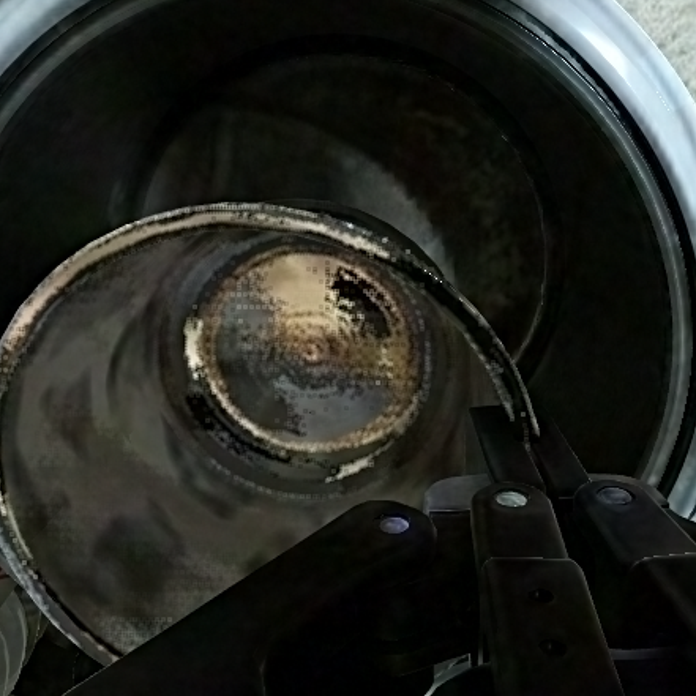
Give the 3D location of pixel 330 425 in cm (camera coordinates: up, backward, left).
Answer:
(-2.2, -23.8, 0.5)

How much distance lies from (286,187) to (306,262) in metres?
0.159

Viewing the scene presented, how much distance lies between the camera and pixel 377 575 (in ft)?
0.358

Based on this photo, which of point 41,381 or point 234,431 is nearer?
point 41,381

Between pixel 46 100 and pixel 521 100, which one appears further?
pixel 521 100

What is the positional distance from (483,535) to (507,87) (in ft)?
0.731

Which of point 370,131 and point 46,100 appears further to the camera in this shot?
point 370,131

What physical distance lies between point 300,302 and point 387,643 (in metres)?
0.121

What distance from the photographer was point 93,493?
0.191 metres

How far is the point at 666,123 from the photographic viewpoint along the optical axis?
22.4cm

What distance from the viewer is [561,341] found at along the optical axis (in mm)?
360

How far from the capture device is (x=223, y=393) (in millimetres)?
237

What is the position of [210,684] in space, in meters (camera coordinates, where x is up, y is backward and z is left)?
(-0.035, -0.088, 0.014)

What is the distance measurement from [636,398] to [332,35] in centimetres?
19.4

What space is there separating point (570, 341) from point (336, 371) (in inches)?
6.00

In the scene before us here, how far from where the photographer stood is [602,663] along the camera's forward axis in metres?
0.082

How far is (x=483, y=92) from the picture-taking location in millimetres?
348

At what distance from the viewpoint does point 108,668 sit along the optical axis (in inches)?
3.56

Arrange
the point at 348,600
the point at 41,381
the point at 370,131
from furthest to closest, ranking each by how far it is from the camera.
the point at 370,131 > the point at 41,381 > the point at 348,600

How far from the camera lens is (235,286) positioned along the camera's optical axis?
0.743 feet

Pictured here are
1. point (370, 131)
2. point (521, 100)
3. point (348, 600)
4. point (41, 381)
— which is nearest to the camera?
point (348, 600)

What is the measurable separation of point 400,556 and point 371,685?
0.022m

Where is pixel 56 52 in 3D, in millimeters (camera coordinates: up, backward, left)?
(82, -229, 81)
